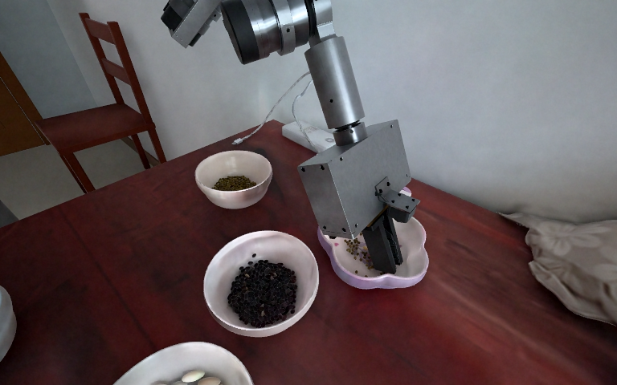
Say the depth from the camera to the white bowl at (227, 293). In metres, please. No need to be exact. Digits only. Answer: 0.30
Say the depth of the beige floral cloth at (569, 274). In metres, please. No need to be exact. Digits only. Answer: 0.32
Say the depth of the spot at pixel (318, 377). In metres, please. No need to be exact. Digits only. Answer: 0.25
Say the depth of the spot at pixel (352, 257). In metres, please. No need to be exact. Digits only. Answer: 0.36
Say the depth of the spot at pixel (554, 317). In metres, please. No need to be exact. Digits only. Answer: 0.31
